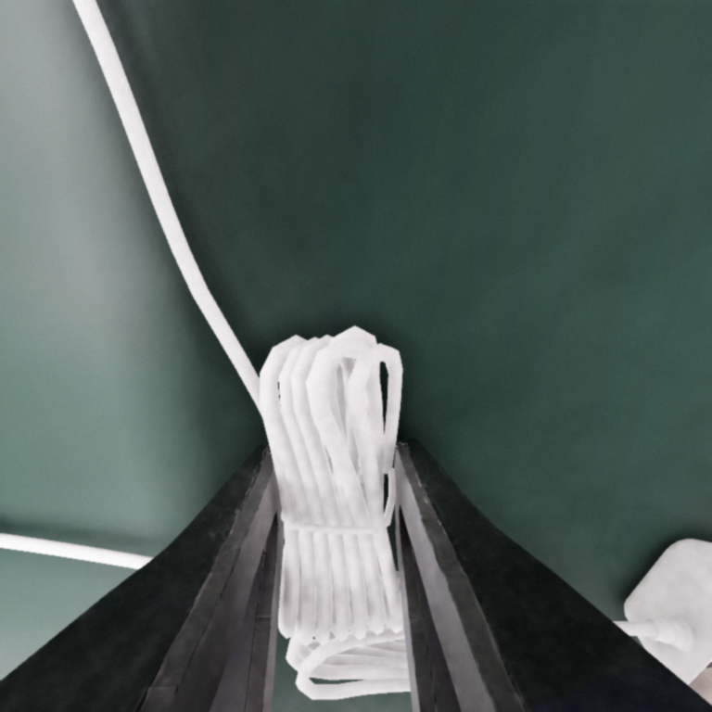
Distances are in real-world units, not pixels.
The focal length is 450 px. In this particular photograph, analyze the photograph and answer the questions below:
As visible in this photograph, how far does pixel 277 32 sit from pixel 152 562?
0.258 feet

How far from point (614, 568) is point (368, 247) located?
0.115 m

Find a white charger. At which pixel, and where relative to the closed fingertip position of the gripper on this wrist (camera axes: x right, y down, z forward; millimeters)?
[344, 510], offset (2, 4, -17)

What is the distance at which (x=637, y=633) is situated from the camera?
108 mm

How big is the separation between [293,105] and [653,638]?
141mm

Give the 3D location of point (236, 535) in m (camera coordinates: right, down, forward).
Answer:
(-0.016, 0.025, 0.062)

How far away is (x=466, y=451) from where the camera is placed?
0.350 feet

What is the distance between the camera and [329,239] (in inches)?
3.31

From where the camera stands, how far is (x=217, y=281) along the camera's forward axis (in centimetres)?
8.6

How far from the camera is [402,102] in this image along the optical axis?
7.5 cm

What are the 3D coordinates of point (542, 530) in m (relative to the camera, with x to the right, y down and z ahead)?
(0.049, 0.046, 0.119)

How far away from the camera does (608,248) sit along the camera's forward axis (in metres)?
0.087

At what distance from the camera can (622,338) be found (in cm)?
9.6

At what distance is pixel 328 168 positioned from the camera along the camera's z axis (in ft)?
0.258

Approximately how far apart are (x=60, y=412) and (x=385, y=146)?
0.282ft

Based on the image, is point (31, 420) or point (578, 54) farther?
point (31, 420)

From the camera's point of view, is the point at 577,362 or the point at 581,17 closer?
the point at 581,17

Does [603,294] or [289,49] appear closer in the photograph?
[289,49]
